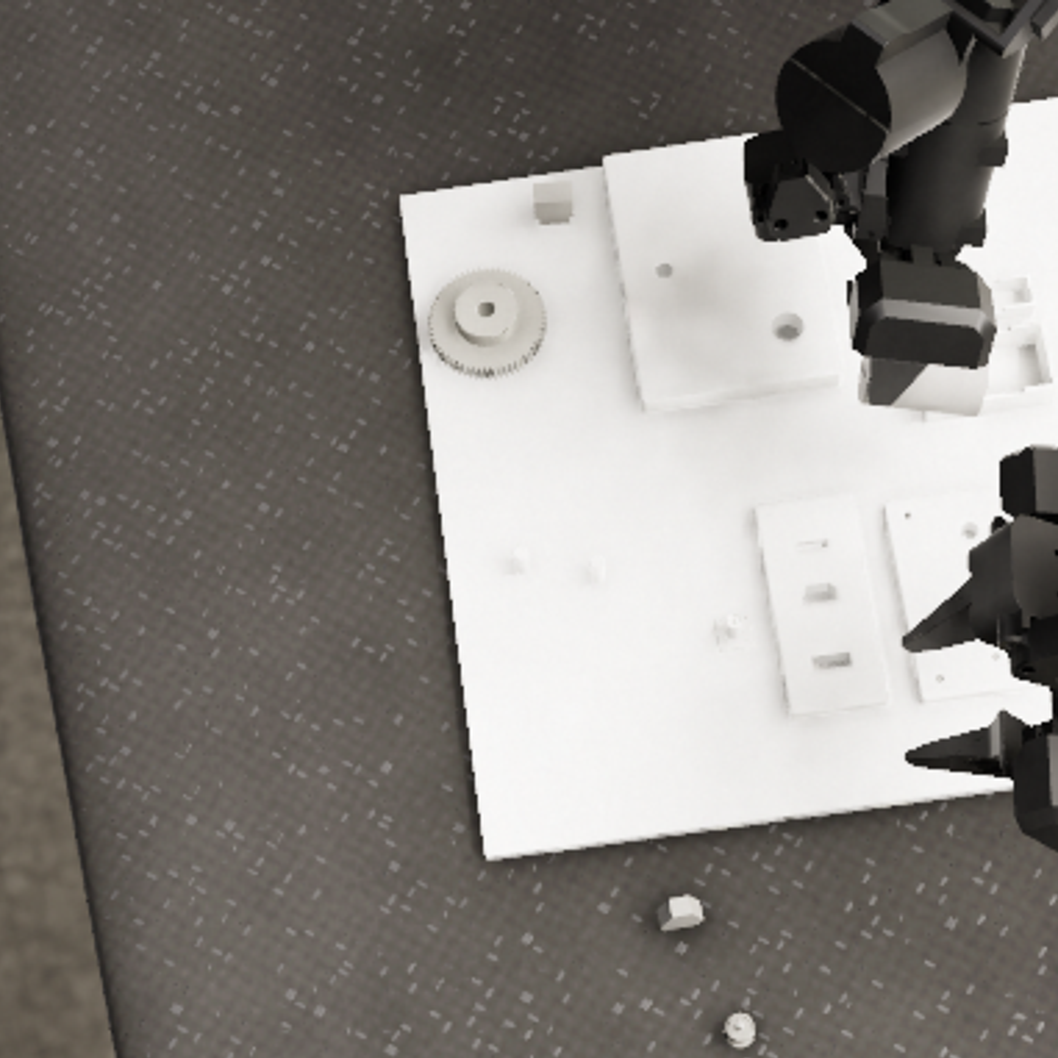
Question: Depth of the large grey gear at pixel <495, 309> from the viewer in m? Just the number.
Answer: 1.40

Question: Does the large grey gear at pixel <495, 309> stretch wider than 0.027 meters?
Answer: yes

